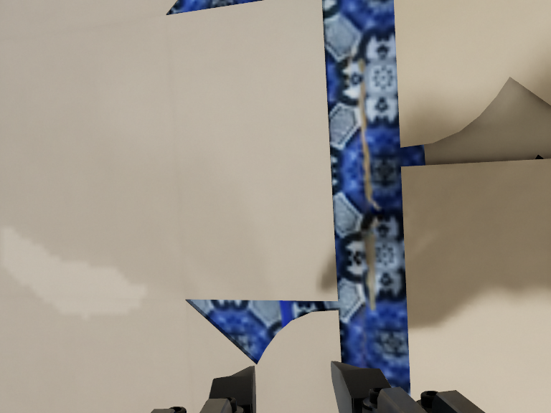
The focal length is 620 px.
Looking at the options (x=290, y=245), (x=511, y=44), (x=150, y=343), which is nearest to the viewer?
(x=511, y=44)

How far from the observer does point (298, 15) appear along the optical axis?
10.45 inches

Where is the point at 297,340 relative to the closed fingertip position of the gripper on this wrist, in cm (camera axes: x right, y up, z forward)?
(0.3, 0.0, 4.7)

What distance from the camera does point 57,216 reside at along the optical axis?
0.313 m

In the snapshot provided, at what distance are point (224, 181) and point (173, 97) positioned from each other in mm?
46

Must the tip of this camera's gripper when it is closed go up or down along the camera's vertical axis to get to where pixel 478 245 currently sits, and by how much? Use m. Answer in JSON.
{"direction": "up", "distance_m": 0.045}

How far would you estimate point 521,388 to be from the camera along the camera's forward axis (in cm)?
22.8

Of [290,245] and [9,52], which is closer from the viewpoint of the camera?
[290,245]

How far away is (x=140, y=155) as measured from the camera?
0.295 metres

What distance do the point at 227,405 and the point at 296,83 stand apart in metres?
0.157

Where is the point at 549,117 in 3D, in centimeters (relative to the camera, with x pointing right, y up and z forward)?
(9.7, 3.2, 22.1)

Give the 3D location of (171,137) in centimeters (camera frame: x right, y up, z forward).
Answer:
(-4.8, 3.2, 28.9)

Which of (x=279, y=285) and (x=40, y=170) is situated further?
(x=40, y=170)

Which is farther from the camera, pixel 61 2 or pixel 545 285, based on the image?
pixel 61 2

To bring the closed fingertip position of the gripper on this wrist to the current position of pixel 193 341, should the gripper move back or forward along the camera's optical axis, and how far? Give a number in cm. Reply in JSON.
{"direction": "forward", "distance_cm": 6.4}

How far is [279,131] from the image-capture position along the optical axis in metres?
0.272

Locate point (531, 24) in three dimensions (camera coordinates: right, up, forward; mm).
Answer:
(89, 64, 218)

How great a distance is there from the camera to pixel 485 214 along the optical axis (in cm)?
22.7

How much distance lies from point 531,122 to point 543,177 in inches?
0.80

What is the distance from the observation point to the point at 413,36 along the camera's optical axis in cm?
23.0

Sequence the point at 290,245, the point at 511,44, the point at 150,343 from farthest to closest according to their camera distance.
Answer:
the point at 150,343 → the point at 290,245 → the point at 511,44

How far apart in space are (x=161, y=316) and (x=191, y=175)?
70 mm

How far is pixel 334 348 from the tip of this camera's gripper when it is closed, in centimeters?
4.6

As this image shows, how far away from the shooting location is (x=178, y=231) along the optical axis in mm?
291

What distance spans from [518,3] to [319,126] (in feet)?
0.294

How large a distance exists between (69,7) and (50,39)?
0.019 meters

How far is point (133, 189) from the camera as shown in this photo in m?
0.298
